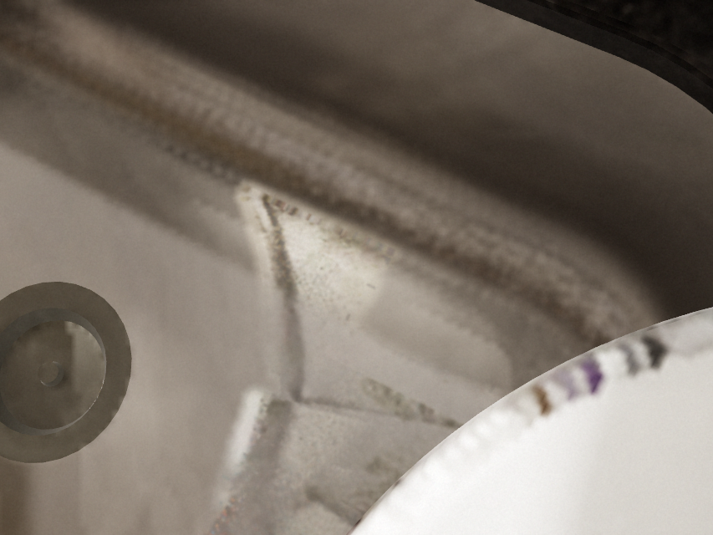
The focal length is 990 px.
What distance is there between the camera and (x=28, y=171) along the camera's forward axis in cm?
48.2

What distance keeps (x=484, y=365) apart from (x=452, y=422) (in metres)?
0.028

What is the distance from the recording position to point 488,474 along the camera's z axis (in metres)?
0.193

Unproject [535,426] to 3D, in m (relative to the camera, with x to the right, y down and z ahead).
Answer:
(0.035, 0.031, 0.194)

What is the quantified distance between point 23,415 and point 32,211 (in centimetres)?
9.8

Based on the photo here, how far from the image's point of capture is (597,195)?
0.373m

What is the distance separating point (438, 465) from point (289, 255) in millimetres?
264

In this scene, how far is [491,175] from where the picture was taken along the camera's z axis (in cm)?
40.5

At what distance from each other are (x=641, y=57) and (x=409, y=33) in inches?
3.47

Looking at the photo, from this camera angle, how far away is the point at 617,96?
1.022 ft

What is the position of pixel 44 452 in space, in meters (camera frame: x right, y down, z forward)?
(-0.139, 0.083, 0.439)

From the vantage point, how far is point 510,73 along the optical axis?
1.091 ft

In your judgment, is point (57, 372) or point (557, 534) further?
point (57, 372)

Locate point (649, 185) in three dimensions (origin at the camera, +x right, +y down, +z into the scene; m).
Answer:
(0.100, -0.028, 0.342)

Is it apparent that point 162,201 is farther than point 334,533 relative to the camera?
Yes

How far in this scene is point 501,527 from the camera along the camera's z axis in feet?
0.632

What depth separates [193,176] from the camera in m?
0.468

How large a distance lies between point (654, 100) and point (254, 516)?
235 millimetres

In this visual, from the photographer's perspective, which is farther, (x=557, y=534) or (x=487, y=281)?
(x=487, y=281)

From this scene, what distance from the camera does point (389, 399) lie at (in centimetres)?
42.3

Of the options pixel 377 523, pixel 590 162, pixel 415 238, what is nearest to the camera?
pixel 377 523

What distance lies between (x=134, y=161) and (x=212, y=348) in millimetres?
103

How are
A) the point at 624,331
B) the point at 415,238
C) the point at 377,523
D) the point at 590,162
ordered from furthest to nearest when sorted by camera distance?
the point at 415,238 → the point at 624,331 → the point at 590,162 → the point at 377,523
